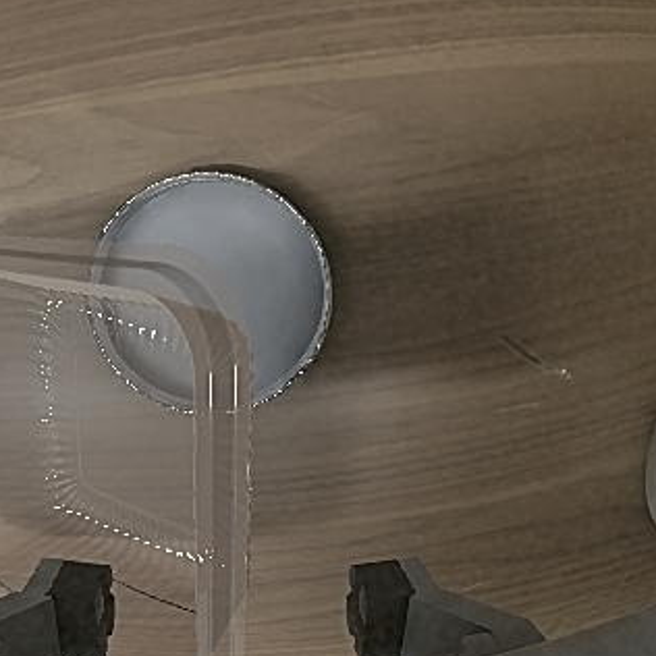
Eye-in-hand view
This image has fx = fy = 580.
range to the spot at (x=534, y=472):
233 mm
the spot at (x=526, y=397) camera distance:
227 mm
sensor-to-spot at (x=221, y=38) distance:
192 mm
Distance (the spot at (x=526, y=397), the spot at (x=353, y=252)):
93 mm
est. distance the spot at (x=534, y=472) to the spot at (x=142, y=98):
219 mm
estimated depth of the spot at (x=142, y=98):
194 mm
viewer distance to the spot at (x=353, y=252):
210 mm
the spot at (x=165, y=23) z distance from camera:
189 mm
